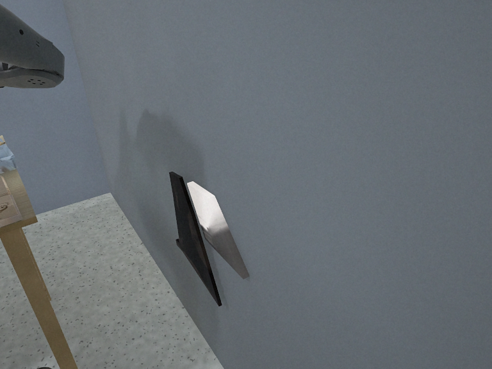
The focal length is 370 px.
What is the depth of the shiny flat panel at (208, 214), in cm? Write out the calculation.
Actual size ≈ 26.9 cm
Edges: (194, 181), (231, 267)
Apparent size = √((231 - 194)² + (267 - 181)²) = 94 px
Depth = focal length · actual size / apparent size = 370 · 26.9 / 94 = 105.9 cm
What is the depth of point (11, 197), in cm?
100.6
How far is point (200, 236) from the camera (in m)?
1.106
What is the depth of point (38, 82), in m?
0.900
